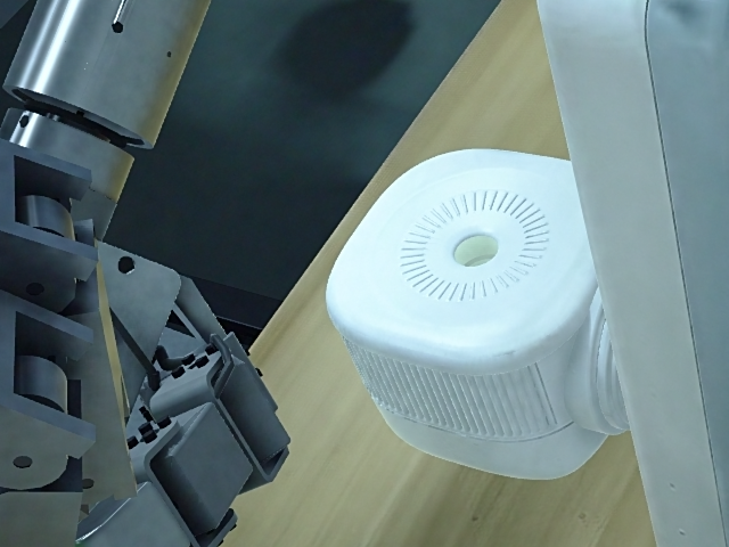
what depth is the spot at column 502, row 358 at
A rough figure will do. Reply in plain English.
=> The depth of the spot at column 502, row 358 is 27 centimeters.
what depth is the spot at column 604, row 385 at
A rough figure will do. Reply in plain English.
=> The depth of the spot at column 604, row 385 is 27 centimeters.
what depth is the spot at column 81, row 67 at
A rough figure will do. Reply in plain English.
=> The depth of the spot at column 81, row 67 is 43 centimeters.
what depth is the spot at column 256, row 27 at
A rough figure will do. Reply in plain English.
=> The depth of the spot at column 256, row 27 is 194 centimeters.
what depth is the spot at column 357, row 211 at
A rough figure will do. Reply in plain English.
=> The depth of the spot at column 357, row 211 is 68 centimeters.
